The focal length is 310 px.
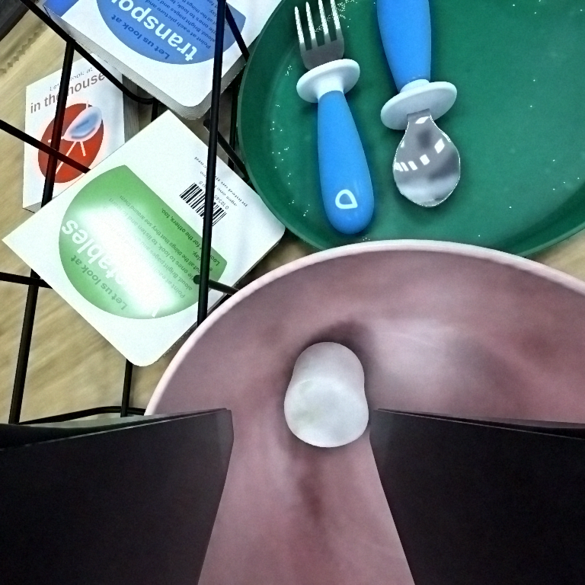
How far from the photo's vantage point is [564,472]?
0.028 m

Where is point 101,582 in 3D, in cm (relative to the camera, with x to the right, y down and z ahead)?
(-2.0, 3.0, 3.2)

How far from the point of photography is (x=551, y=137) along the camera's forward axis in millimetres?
137

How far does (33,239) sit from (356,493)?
184 mm

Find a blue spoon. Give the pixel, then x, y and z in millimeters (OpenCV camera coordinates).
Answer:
(410,32), at (55, -121, 145)

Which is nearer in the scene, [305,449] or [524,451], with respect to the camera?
[524,451]

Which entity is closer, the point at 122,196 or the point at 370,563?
the point at 370,563

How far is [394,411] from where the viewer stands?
0.073 metres

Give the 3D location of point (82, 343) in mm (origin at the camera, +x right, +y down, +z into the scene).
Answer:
(-135, 33, 201)

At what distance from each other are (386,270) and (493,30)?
6.09 inches

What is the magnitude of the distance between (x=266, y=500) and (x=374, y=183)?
152 millimetres

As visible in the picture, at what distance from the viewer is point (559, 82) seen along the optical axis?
0.139 metres

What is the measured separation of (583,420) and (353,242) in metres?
0.105

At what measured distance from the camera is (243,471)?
124 mm

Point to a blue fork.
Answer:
(333, 142)

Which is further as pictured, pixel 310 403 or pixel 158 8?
pixel 158 8

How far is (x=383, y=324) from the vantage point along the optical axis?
0.139 metres

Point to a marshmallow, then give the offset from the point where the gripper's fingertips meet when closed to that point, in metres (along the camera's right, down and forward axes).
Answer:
(326, 388), offset (0.009, -0.003, 0.020)

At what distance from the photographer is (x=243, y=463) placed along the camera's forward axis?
4.92 inches

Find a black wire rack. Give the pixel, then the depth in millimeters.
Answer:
(210, 185), 125 millimeters

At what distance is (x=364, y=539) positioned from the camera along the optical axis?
132mm
